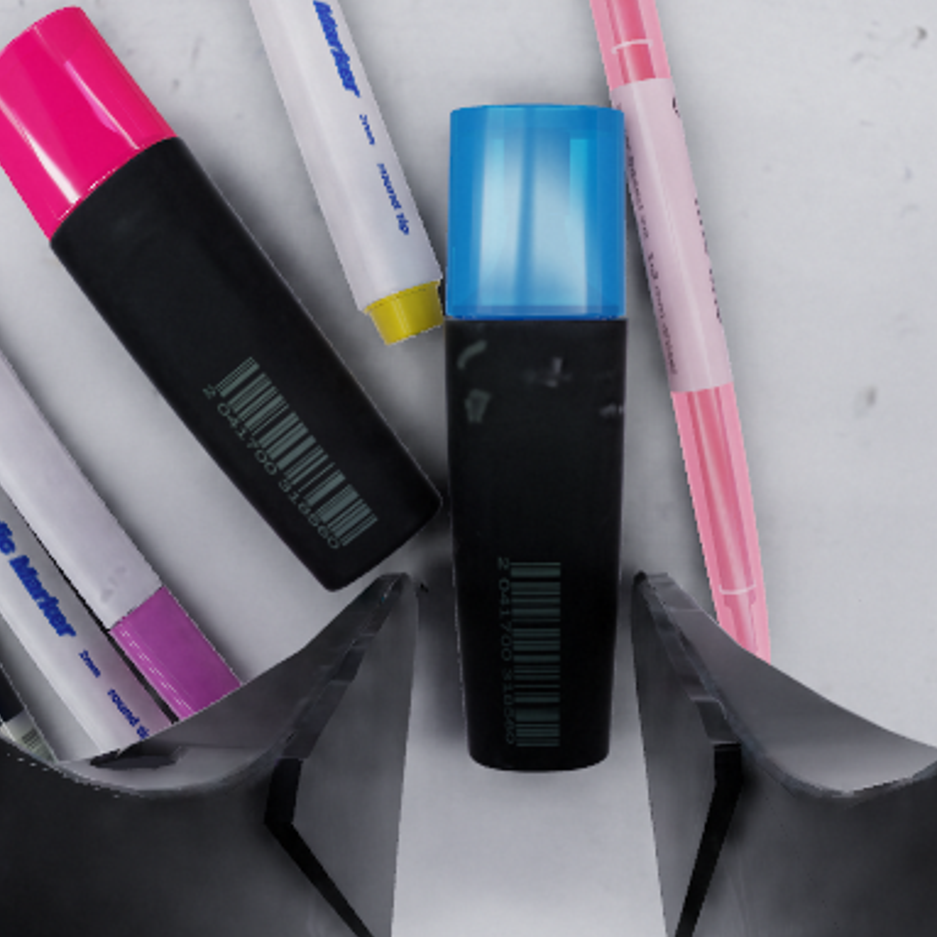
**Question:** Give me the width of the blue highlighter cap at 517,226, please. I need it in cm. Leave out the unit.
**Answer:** 2.6

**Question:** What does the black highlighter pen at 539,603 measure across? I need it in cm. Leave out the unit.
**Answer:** 2.6

